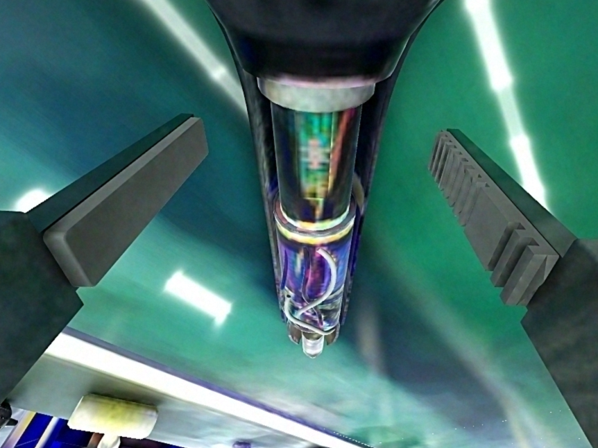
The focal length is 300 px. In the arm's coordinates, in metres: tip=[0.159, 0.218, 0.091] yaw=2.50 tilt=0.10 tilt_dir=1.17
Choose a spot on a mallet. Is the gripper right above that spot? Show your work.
Mallet: at (131, 417)
Spot straight below the gripper: (322, 110)
Gap right in the picture ≈ -0.201 m
Gap up in the picture ≈ -0.360 m
Picture right, in the arm's axes = (cos(yaw), sin(yaw)) = (cos(2.50), sin(2.50)) = (-0.801, 0.598)
Picture up, in the arm's axes = (-sin(yaw), cos(yaw)) = (-0.598, -0.801)
Move = gap right * picture right + gap up * picture up = -0.201 * (-0.801, 0.598) + (-0.360) * (-0.598, -0.801) = (0.376, 0.168) m
Target = tip + move = (0.159, 0.218) + (0.376, 0.168) = (0.535, 0.386) m
Distance to move = sqrt(0.376^2 + 0.168^2) = 0.412 m
Lined up (within 0.02 m)? 0.412 >= 0.02, so no
